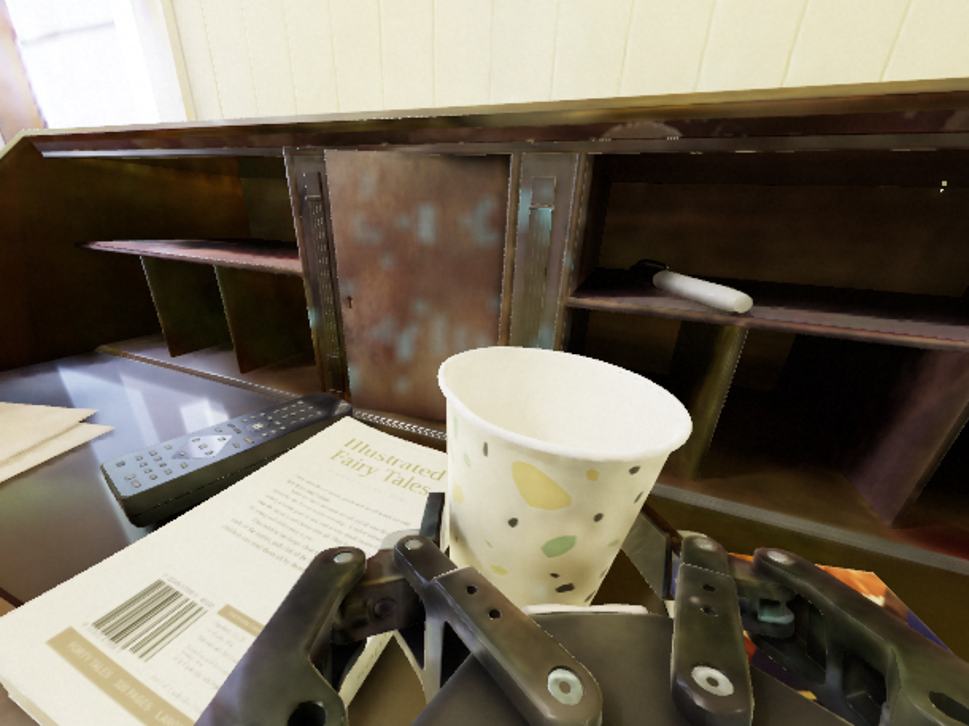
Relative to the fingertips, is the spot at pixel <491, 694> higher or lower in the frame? lower
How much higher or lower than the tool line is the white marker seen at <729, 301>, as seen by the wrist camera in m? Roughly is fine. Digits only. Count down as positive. -0.10
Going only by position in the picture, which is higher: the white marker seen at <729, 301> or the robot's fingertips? the white marker seen at <729, 301>
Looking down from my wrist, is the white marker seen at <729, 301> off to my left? no
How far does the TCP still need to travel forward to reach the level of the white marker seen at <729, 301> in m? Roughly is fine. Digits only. 0.07
